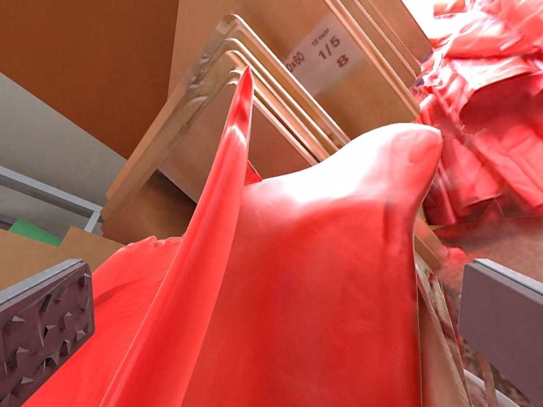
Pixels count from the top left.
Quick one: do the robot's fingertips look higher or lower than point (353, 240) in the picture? Lower
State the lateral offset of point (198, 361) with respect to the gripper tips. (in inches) Left 1.8 in
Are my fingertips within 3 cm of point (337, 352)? No
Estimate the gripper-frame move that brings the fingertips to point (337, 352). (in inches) Right 1.0 in; down 1.8 in; forward 1.6 in
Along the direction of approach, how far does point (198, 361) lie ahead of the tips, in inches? 3.4 in
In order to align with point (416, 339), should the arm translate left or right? Right
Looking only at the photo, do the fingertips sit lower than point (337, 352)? No
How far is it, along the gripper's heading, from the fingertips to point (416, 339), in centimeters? 4.4 cm
